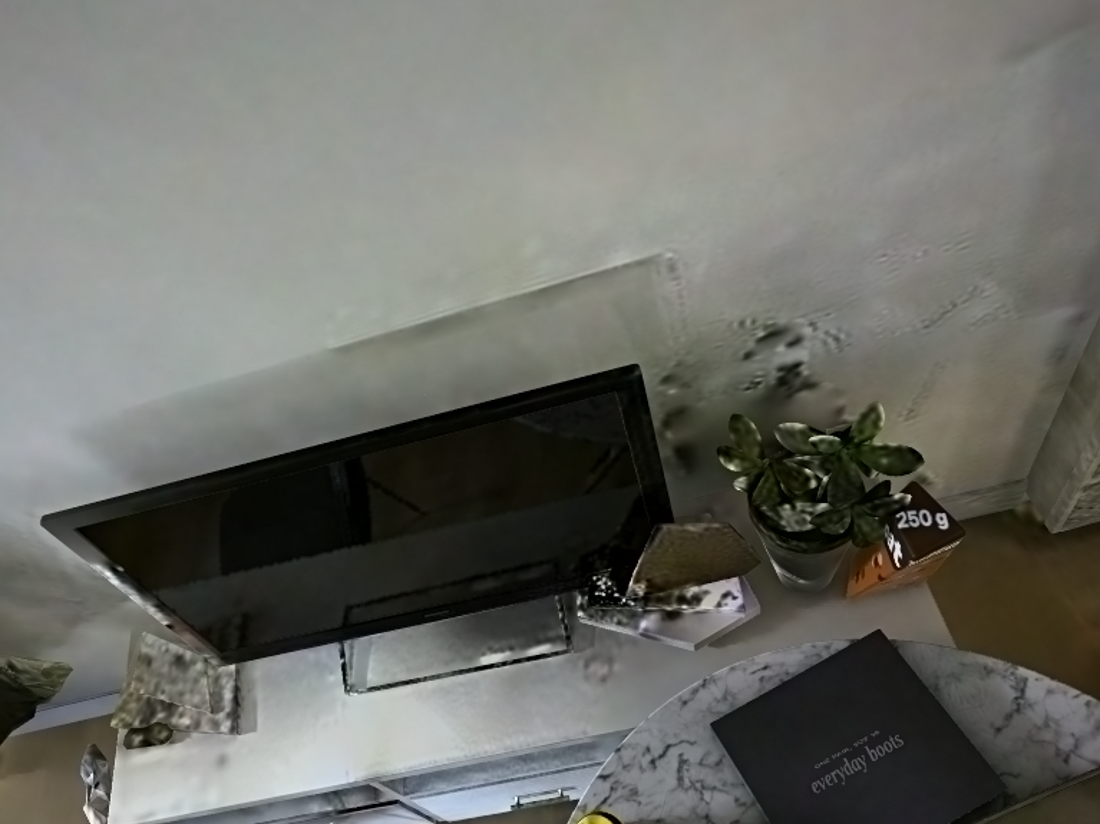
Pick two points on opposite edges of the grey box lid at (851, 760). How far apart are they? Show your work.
Real size ≈ 30.7 cm
Endpoints: (761, 812), (943, 708)
Apparent size = √((943 - 761)² + (812 - 708)²) = 210 px
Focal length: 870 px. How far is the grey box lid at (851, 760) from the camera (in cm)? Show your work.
Distance = focal length × real size / apparent size = 870 × 30.7 / 210 = 127.2 cm
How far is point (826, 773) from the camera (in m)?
1.264
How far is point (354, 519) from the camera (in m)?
1.442
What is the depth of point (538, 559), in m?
1.582
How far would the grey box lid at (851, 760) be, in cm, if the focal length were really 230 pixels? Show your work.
Distance = focal length × real size / apparent size = 230 × 30.7 / 210 = 33.6 cm
